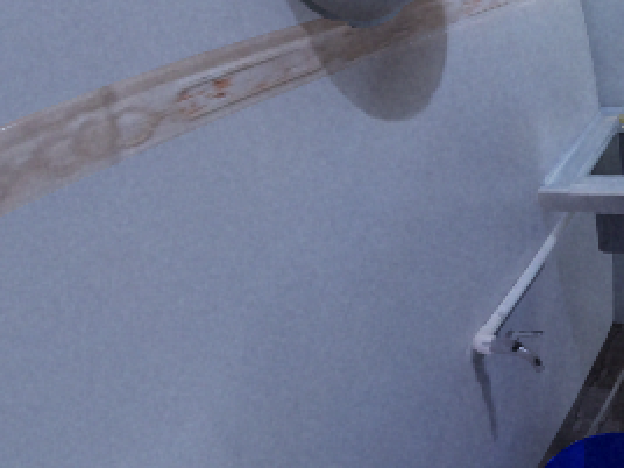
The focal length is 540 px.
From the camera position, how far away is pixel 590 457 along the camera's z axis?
3.235 ft

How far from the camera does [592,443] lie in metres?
0.974

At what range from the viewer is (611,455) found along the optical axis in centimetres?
97.2

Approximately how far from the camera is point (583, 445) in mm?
977

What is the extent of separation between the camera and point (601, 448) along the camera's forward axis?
0.974m
